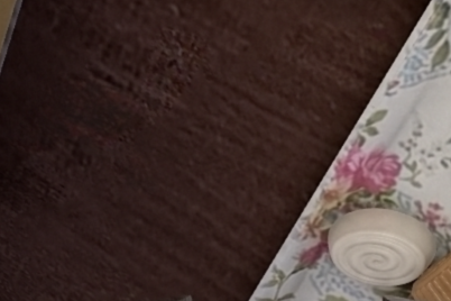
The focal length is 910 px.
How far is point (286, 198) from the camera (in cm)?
35.4
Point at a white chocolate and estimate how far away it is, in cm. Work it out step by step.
Pixel: (389, 240)
Opposite edges: (328, 247), (436, 247)
Apparent size = 436 − 328 = 108 px
Real size ≈ 3.9 cm
Depth = focal length × real size ÷ apparent size = 910 × 3.9 ÷ 108 = 32.9 cm
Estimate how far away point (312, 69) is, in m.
0.33
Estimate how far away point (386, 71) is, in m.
0.32
